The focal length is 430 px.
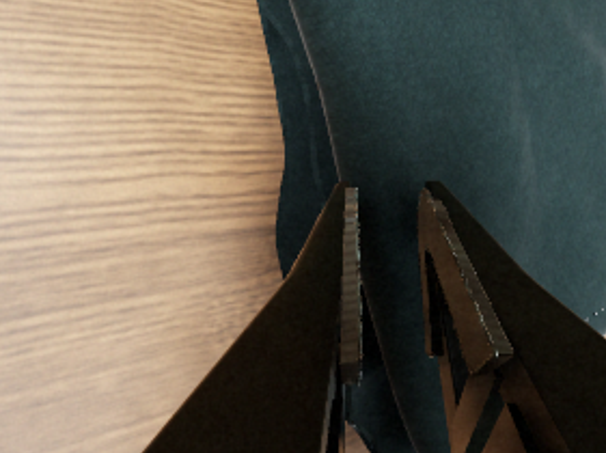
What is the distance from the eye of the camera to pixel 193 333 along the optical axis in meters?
0.132

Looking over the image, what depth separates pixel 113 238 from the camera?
0.120 meters

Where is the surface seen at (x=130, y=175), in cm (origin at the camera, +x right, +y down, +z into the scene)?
(-4.3, -1.6, 11.8)

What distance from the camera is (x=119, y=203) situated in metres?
0.119

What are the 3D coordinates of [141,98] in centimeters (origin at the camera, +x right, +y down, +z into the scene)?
(-4.2, -3.6, 11.5)

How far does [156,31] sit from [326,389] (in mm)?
105

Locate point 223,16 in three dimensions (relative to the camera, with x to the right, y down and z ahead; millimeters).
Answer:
(-23, -63, 118)

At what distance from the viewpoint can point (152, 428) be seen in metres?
0.132

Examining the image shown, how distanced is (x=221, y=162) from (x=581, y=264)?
116mm

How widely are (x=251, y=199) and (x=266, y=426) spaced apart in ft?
0.305

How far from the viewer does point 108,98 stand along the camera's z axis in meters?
0.112

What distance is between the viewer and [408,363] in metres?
0.114

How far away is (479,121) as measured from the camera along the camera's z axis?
10.1 centimetres

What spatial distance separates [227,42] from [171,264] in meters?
0.064

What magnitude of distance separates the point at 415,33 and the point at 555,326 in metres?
0.063

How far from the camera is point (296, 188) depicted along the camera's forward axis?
127 millimetres

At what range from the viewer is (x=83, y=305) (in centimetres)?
12.0
